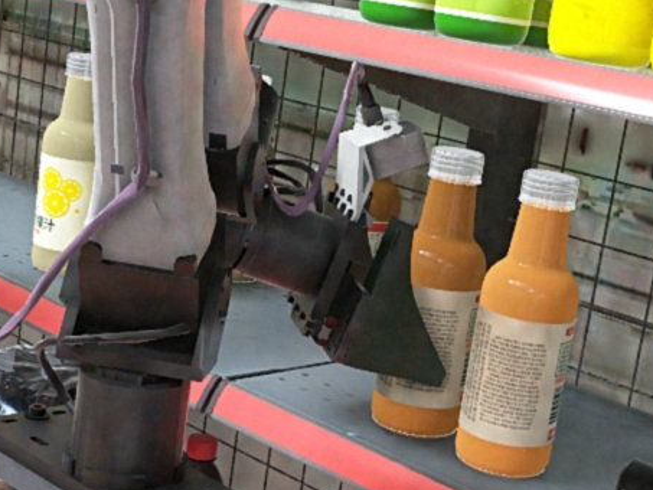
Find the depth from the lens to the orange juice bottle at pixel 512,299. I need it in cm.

Maybe 81.5cm.

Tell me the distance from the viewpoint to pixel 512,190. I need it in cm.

Maybe 117.7cm.

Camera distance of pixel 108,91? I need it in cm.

Somewhere near 63.4cm.

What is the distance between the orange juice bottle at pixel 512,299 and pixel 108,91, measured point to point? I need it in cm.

About 30.8cm, straight-line.

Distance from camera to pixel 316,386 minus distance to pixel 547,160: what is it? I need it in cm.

Estimated -19.9cm.

